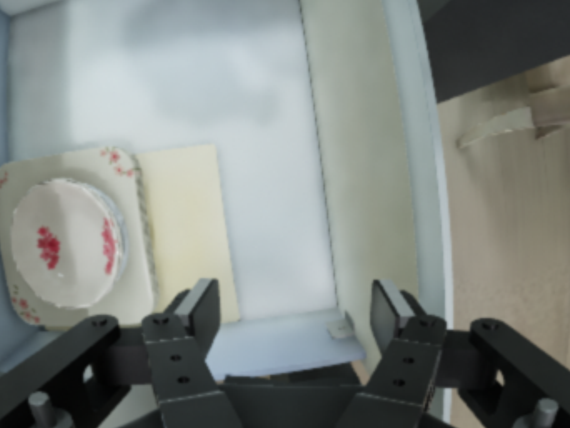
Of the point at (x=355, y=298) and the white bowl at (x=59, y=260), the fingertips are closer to the point at (x=355, y=298).
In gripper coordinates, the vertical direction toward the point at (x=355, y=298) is down.
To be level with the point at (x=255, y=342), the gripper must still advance 29 centimeters.
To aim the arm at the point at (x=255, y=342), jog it 5 centimeters left and 19 centimeters down.
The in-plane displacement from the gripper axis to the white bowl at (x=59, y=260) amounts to 32 centimeters left and 9 centimeters down.
